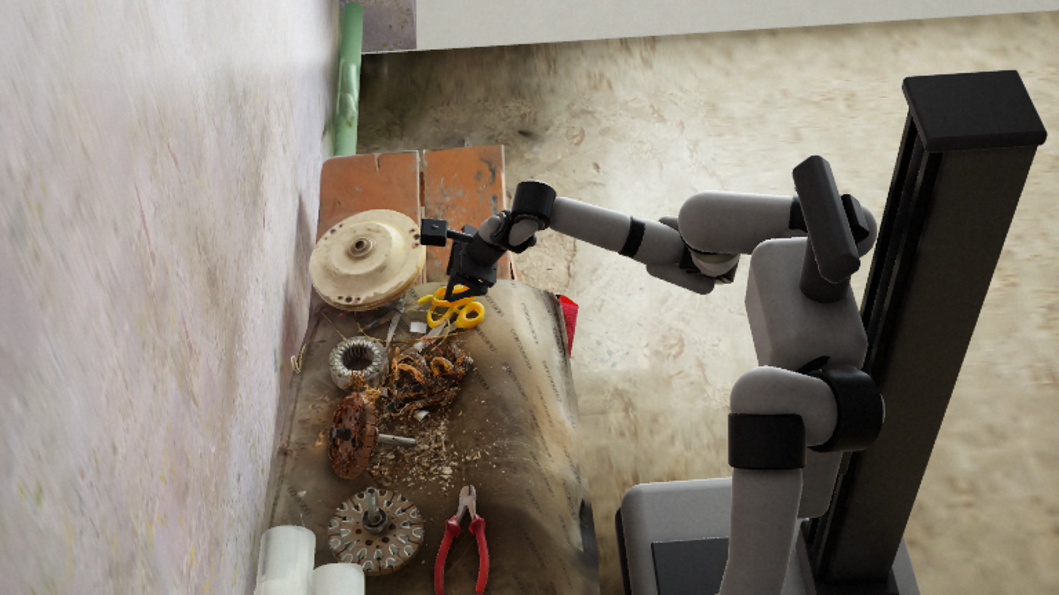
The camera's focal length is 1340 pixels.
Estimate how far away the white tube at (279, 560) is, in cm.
185.2
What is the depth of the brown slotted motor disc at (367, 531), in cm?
191.8
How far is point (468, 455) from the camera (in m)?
2.047
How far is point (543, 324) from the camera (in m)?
2.268
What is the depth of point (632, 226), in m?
2.045
